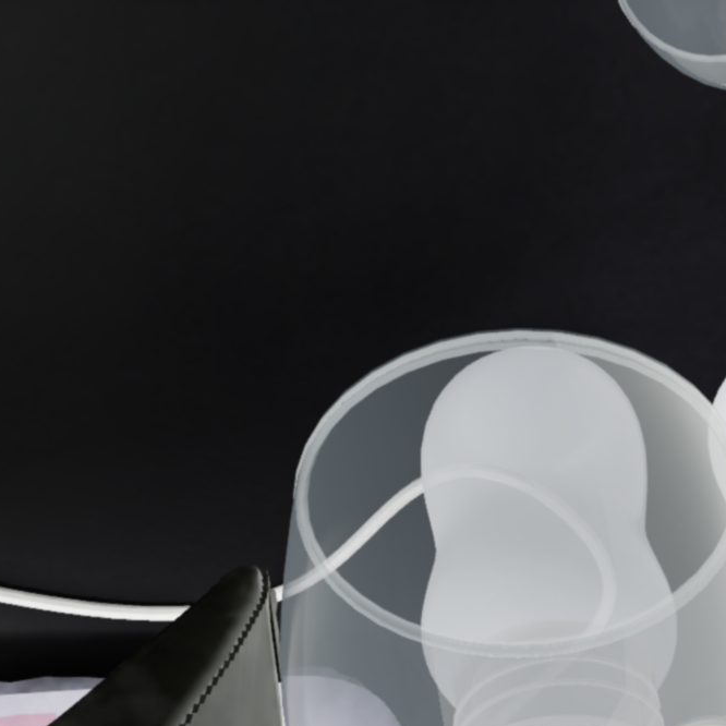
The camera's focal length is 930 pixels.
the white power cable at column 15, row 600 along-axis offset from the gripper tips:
14.3 centimeters.
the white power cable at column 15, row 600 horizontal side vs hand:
Left.
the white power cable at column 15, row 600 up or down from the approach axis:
Down.
